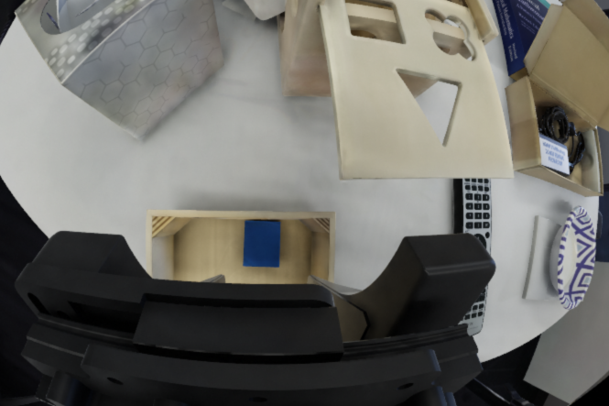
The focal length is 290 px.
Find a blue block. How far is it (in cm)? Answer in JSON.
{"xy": [265, 244], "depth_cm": 23.1}
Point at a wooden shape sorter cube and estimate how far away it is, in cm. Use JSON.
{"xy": [365, 114], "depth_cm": 13.0}
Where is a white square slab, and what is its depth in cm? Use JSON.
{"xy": [540, 283], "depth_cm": 25.9}
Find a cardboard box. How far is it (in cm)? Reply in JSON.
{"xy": [557, 73], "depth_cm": 22.2}
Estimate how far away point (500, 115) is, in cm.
13.8
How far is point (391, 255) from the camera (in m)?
0.257
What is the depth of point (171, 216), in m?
0.187
